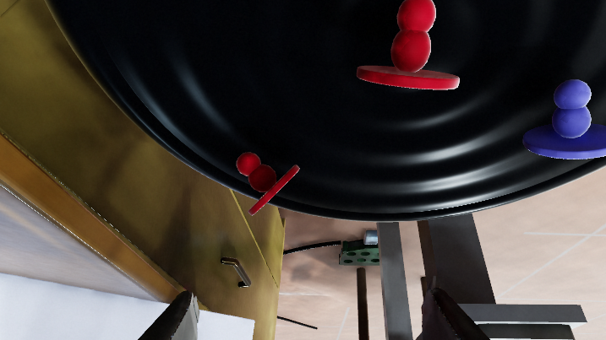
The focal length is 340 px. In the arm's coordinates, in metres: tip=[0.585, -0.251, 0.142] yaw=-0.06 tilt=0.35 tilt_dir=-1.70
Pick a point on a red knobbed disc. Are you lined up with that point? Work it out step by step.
Red knobbed disc: pixel (413, 52)
Going straight down, the gripper lands at: (322, 58)
Gap right in the image ≈ 0.033 m
Gap up in the image ≈ 0.030 m
Image right, in the arm's axes = (cos(yaw), sin(yaw)) = (cos(-0.06), sin(-0.06)) = (0.998, -0.060)
Image up, in the arm's axes = (-sin(yaw), cos(yaw)) = (0.060, 0.998)
Move = gap right × image right + gap up × image up = 0.033 × (0.998, -0.060) + 0.030 × (0.060, 0.998) = (0.035, 0.028) m
Target = tip + move = (0.585, -0.251) + (0.035, 0.028) = (0.620, -0.223) m
Distance to move = √(0.035² + 0.028²) = 0.045 m
Lined up (within 0.02 m)? 0.045 ≥ 0.02, so no
